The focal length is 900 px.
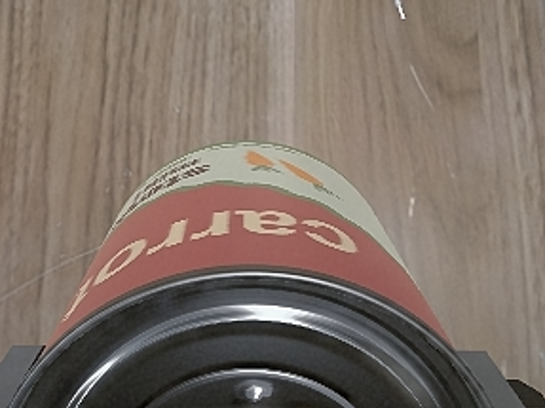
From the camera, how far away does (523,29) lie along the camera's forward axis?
388 mm

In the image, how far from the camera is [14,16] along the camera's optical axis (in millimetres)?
384

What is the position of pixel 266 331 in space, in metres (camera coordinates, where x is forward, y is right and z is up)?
(0.110, -0.001, -0.016)

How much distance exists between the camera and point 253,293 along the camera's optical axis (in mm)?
109

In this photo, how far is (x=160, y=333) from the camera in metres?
0.11

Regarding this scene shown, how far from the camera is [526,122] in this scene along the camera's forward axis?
375mm

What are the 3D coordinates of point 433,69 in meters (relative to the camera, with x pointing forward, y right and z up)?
(0.381, 0.067, 0.056)

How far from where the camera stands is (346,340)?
0.360 feet

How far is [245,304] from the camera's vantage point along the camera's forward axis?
0.11 meters

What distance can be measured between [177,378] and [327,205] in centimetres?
4.8

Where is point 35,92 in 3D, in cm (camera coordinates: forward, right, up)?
(37.3, -9.8, 4.6)

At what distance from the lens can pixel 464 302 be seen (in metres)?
0.35

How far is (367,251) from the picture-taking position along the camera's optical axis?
0.425ft

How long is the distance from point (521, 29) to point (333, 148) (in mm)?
98

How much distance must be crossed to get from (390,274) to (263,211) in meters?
0.02
